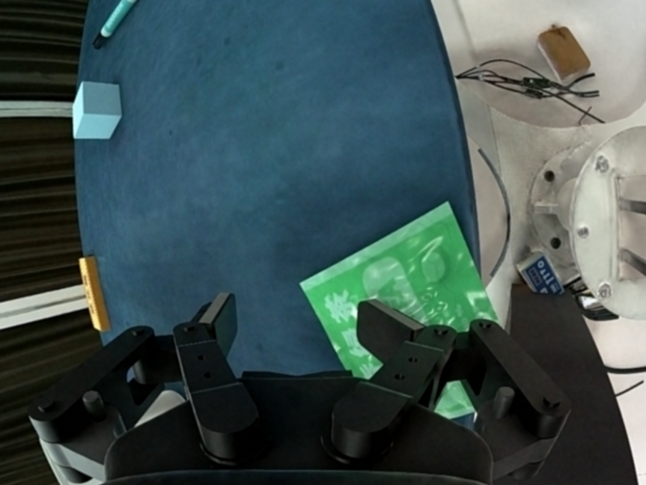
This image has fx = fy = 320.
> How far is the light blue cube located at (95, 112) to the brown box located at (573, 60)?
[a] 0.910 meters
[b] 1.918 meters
a
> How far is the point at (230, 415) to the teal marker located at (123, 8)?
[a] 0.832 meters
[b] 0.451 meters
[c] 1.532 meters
b
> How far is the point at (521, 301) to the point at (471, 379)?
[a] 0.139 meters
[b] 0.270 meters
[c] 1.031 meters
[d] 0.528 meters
d
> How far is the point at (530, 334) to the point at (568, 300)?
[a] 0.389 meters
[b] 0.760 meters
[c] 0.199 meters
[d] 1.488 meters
c
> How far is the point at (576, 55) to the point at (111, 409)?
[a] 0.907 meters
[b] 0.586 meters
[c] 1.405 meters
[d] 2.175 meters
a
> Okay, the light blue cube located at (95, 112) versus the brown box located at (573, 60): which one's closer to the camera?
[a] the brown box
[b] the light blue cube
b
